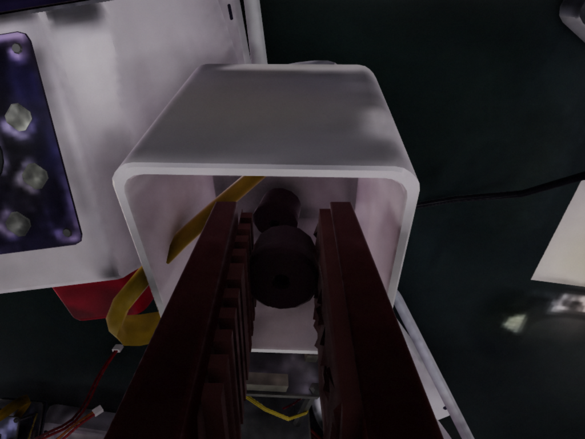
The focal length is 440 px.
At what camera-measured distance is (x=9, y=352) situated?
0.389m

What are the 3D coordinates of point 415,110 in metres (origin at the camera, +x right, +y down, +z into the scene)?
(0.079, -0.070, 0.286)

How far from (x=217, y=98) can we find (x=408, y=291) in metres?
0.297

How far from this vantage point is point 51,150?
0.110 metres

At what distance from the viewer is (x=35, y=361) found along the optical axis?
0.394 m

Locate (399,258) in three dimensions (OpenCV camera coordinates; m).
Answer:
(0.020, 0.007, 0.082)

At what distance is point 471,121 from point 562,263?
14.3 centimetres

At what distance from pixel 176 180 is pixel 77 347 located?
1.148ft

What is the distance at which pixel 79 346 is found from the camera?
0.385m

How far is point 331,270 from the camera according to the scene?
63mm

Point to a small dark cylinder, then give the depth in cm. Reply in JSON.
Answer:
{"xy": [285, 286], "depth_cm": 7.6}

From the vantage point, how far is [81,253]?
0.117 metres

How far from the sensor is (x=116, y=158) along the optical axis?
115 mm

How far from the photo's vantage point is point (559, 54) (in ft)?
0.883

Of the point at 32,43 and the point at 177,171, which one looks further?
the point at 32,43

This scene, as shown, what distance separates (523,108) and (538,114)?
0.011 m

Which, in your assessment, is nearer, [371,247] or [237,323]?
[237,323]

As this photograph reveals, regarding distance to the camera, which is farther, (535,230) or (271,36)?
(535,230)
